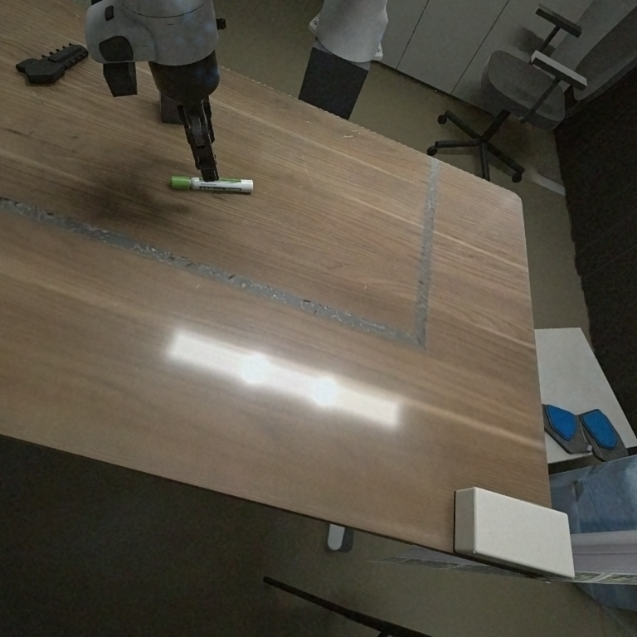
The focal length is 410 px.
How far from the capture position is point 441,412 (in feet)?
1.88

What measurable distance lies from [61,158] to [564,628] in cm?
187.6

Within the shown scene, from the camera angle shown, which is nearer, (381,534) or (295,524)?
(381,534)

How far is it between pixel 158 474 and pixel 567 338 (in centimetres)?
160.2

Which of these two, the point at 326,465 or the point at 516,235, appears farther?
the point at 516,235

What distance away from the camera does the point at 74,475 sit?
1124mm

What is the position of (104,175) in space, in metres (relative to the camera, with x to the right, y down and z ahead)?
(-0.310, -0.207, 0.586)

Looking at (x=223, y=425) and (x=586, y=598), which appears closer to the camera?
(x=223, y=425)

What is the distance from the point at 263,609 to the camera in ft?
3.65

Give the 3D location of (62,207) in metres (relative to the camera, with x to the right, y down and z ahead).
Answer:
(-0.343, -0.148, 0.542)

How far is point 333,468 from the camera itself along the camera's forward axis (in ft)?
1.60

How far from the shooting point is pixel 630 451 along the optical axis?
166.0cm

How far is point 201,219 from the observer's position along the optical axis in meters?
0.60

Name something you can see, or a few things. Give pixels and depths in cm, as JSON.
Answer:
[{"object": "white box", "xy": [547, 539], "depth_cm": 48.1}]

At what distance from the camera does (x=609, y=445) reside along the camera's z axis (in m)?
1.34

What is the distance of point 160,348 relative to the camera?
19.43 inches

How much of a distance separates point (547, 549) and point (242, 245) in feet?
1.82

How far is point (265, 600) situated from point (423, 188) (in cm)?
114.3
